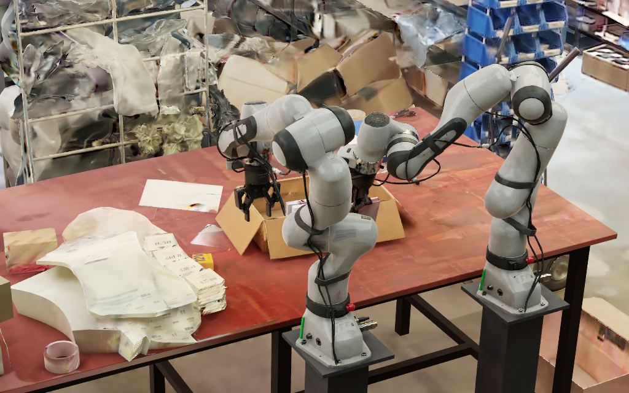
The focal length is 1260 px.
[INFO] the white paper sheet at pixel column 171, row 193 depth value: 14.3 feet
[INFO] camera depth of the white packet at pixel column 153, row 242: 12.5 feet
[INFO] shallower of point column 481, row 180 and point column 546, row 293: Point column 546, row 293
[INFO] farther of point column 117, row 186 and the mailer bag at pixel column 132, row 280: Point column 117, row 186
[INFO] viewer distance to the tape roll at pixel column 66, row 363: 11.0 feet
